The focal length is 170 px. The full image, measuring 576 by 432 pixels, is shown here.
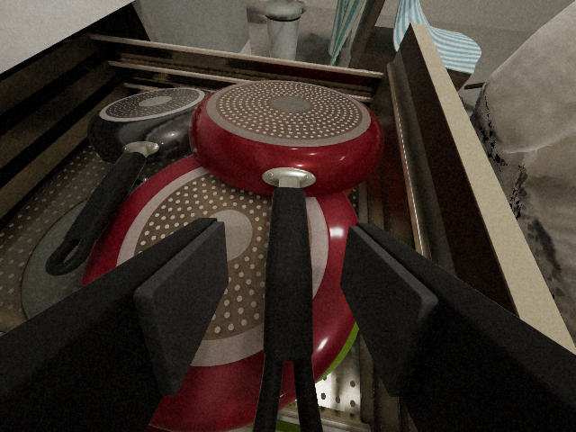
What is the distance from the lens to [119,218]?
6.89 inches

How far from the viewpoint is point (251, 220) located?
166mm

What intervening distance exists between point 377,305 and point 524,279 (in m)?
0.115

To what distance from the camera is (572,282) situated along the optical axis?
29.4 cm

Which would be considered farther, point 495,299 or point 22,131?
point 22,131

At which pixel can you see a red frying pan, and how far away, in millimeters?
(300, 119), 198 millimeters

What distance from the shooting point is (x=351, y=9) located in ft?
1.898

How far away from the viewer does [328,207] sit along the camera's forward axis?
0.172m

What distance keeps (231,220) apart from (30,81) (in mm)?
407

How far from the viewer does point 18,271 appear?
0.236 m

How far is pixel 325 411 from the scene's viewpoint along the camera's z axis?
171 millimetres

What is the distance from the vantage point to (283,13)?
1181mm

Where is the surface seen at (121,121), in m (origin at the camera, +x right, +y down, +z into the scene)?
(-0.233, -0.131, 0.241)

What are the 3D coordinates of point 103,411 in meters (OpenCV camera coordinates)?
(-0.026, 0.027, 0.024)

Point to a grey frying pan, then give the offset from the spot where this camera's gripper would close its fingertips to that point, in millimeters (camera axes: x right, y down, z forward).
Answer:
[165,126], offset (-171, -141, 175)

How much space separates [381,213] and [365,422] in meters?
0.211

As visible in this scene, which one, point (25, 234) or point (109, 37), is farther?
point (109, 37)

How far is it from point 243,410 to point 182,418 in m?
0.038

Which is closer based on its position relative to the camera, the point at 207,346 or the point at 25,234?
the point at 207,346
